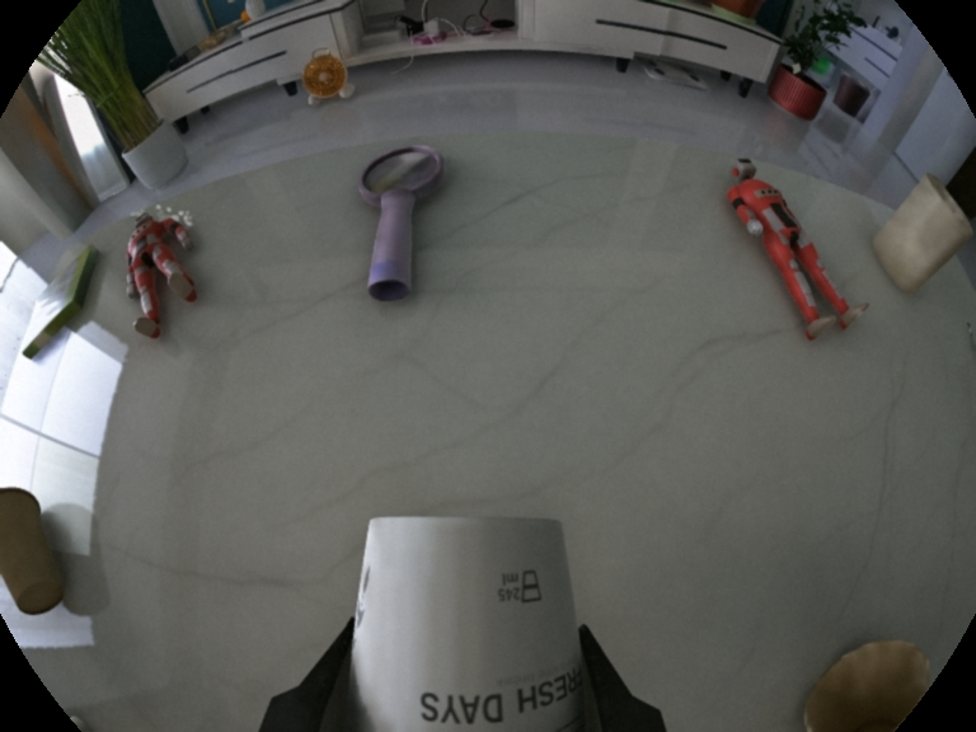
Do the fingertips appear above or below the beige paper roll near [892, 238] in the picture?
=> Below.
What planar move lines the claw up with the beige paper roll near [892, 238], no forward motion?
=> Right: 15.2 inches / up: 6.1 inches.
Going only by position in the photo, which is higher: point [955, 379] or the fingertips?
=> Point [955, 379].
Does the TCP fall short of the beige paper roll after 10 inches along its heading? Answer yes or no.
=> No.
